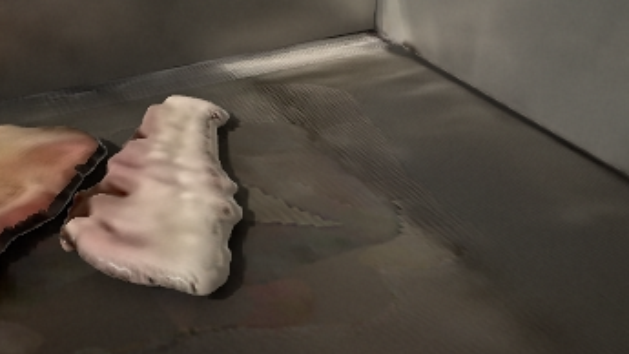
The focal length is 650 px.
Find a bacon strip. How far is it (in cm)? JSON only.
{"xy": [157, 230], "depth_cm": 22.3}
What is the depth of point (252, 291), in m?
0.211
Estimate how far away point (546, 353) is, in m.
0.190
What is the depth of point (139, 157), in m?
0.262
